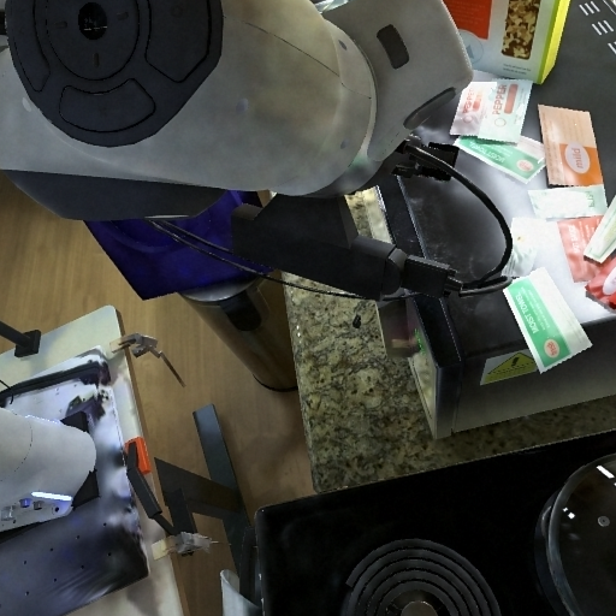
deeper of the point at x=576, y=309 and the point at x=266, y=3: the point at x=576, y=309
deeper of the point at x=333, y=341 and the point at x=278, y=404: the point at x=278, y=404
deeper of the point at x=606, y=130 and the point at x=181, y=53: the point at x=606, y=130
